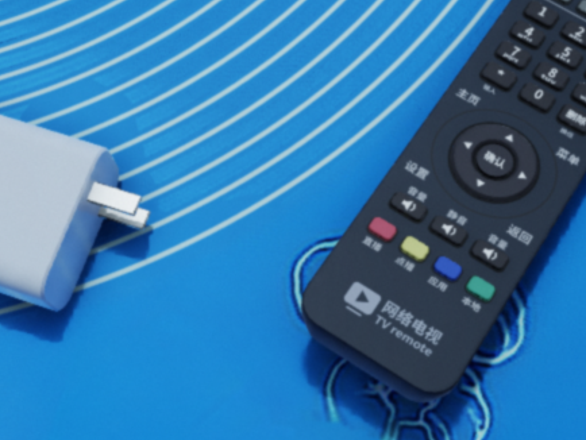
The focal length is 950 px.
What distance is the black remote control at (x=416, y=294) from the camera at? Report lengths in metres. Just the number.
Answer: 0.254
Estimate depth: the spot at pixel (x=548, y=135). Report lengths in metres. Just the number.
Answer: 0.277
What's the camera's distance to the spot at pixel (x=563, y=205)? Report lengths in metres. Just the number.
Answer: 0.267
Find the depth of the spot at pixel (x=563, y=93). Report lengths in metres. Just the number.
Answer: 0.283
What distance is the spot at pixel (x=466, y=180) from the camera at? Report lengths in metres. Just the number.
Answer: 0.268
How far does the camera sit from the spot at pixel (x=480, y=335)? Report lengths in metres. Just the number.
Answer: 0.249
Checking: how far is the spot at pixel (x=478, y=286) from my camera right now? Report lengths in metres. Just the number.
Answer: 0.254
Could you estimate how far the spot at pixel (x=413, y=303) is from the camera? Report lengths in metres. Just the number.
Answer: 0.252
